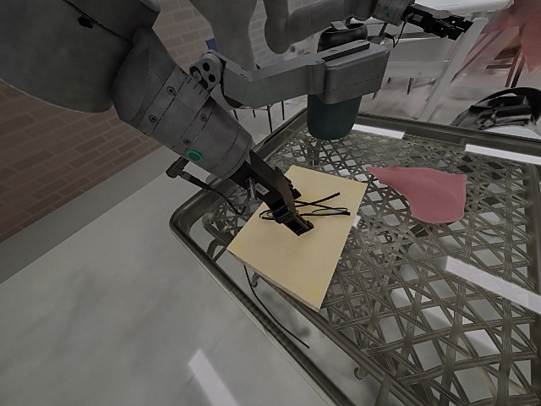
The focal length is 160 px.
Which object, point x=516, y=111 or point x=277, y=271, has more distance to the camera? Answer: point x=516, y=111
Camera-wise, point x=275, y=249 or point x=75, y=99, which is closer? Answer: point x=75, y=99
Find the depth of the pink cloth near x=431, y=194. In centimetres, please. No need to be exact. Answer: 27
Depth to the black framed eyeglasses near x=344, y=210, please. In centimetres, please. No need to be exact. Answer: 24
distance from camera to point x=297, y=39 in centimetres? No need to be exact. Answer: 62
Please compute the straight-line distance between the pink cloth near x=431, y=194 and the black framed eyeglasses near x=344, y=210. In centimetres, please. No need to be exact. Answer: 16
whether point x=236, y=166 is farther from the viewer than point x=133, y=114
Return a boolean. Answer: true
